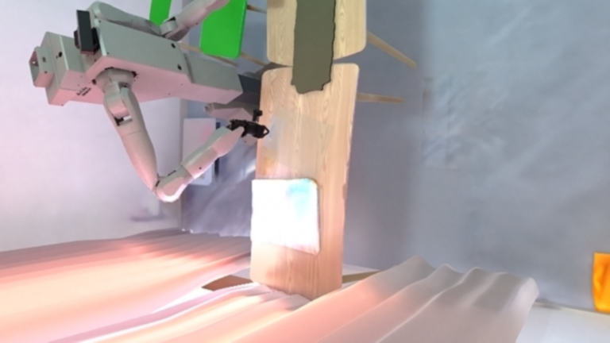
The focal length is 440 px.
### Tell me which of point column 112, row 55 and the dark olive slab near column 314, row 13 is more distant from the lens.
the dark olive slab near column 314, row 13

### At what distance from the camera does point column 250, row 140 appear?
about 2.93 meters

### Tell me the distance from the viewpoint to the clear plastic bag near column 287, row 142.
about 2.29 meters

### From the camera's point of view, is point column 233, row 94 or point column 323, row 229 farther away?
point column 233, row 94

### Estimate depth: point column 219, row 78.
about 2.38 meters

